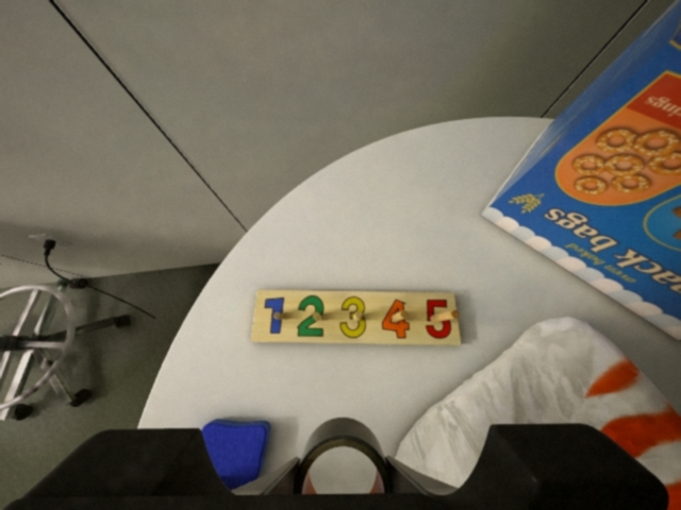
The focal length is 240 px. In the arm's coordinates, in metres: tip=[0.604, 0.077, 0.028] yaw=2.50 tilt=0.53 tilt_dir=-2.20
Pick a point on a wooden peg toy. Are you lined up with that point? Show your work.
Wooden peg toy: at (291, 324)
Spot straight below the gripper: (340, 405)
Gap right in the picture ~ -0.052 m
Gap up in the picture ~ 0.077 m
Picture right, in the arm's axes = (cos(yaw), sin(yaw)) = (cos(2.50), sin(2.50)) = (-0.801, 0.598)
Picture up, in the arm's axes = (-sin(yaw), cos(yaw)) = (-0.598, -0.801)
Move = gap right * picture right + gap up * picture up = -0.052 * (-0.801, 0.598) + 0.077 * (-0.598, -0.801) = (-0.004, -0.093) m
New position = tip + move = (0.604, 0.077) + (-0.004, -0.093) = (0.600, -0.016) m
Distance to move = sqrt((-0.004)**2 + (-0.093)**2) = 0.093 m
Lined up (within 0.02 m)? 0.093 >= 0.02, so no
